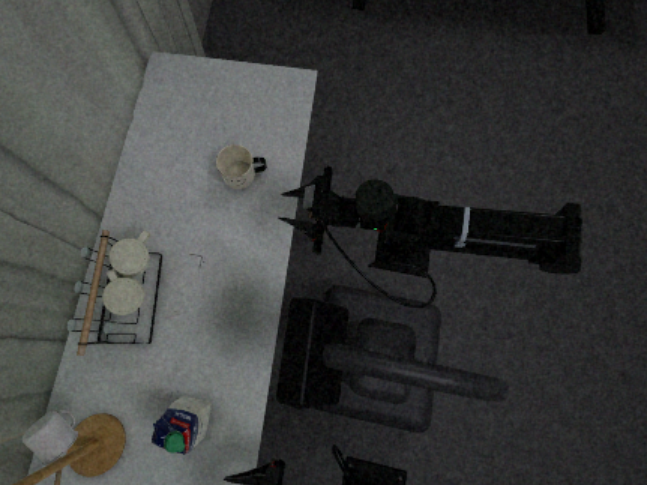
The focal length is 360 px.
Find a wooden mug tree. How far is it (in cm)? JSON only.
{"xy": [102, 449], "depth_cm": 82.2}
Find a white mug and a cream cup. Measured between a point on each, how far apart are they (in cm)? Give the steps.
White mug: at (45, 439), depth ≈ 68.0 cm
Cream cup: at (233, 164), depth ≈ 100.0 cm
Gap in the image plane ≈ 66.8 cm
Depth gap = 100.0 − 68.0 = 32.0 cm
Straight-line distance = √(gap in the image plane² + depth gap²) = √(66.8² + 32.0²) = 74.1 cm
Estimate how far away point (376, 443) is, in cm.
148.7
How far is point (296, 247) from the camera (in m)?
1.701
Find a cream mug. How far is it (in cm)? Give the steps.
Position in the image: (131, 265)
Edges: (129, 238), (129, 276)
Apparent size = 276 − 238 = 38 px
Actual size ≈ 8.3 cm
Distance = focal length × actual size ÷ apparent size = 360 × 8.3 ÷ 38 = 78.6 cm
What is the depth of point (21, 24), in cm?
64.1
